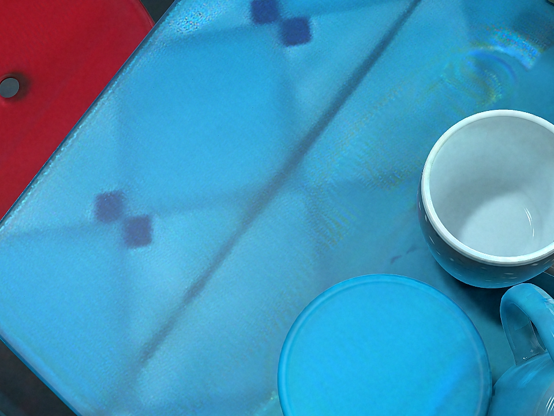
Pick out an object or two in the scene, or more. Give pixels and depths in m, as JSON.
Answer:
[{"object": "speckled mug", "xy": [505, 229], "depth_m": 0.548}]

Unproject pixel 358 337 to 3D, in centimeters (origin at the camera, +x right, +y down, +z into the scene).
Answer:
(3.9, 6.3, 45.3)

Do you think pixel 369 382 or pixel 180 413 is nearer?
pixel 369 382

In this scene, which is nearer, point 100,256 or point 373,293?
point 373,293

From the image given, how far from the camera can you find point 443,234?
462 millimetres

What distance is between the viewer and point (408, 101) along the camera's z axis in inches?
23.01

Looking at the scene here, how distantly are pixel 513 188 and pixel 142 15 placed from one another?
491 mm

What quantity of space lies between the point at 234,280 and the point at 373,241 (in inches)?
3.44

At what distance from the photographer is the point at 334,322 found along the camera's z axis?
45.7 cm

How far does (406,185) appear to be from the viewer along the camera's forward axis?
56.9cm

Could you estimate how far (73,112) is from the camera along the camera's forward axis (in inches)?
35.36

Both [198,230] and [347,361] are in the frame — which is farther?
[198,230]

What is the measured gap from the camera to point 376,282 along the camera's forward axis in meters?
0.459

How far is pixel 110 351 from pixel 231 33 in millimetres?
220

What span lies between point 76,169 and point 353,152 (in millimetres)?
179

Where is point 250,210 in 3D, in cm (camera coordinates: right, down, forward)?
(-1.7, 0.2, 57.7)

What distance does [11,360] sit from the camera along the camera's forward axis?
0.782m

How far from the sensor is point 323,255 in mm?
564
